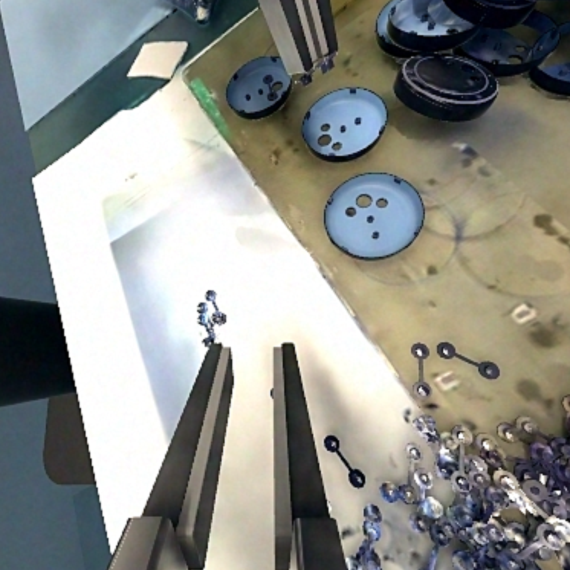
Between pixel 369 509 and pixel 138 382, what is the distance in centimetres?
18.9

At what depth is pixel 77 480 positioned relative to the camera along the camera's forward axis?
58.5cm

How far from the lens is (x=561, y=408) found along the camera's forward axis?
0.15 meters

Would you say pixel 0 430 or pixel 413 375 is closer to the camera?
pixel 413 375

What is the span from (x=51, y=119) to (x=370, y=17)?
42.4cm

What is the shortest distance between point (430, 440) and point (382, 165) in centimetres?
18.8

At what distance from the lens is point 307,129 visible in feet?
0.70

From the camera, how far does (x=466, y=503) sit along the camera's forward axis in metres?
0.15

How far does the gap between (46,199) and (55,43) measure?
0.30 metres

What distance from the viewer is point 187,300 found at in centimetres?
21.8

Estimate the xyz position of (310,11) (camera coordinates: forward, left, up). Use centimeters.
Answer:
(9.3, -1.0, 10.7)

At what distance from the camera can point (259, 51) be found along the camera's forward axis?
250 mm

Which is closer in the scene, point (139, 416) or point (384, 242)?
point (384, 242)

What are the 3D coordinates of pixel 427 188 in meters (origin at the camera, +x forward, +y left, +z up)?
(0.185, -0.101, 0.071)

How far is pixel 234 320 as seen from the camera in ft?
0.67

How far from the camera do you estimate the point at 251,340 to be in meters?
0.20

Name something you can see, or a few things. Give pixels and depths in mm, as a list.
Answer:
- white card [158,57]: 293 mm

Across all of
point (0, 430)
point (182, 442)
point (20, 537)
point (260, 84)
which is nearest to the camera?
point (182, 442)
